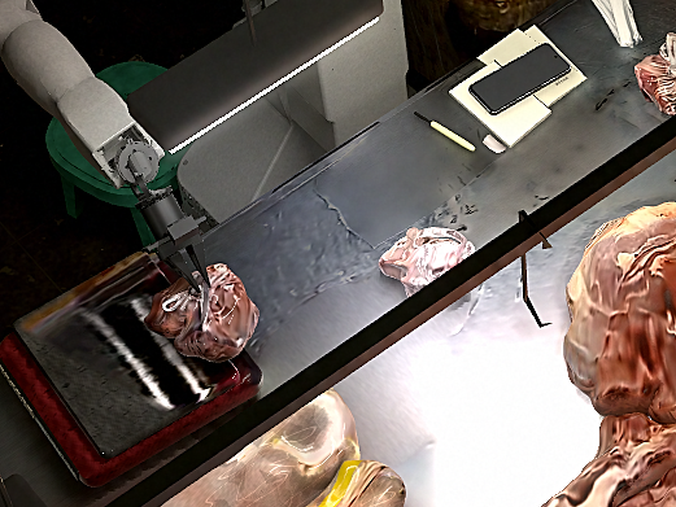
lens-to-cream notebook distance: 406 cm
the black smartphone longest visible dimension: 17 cm
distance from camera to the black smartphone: 408 cm
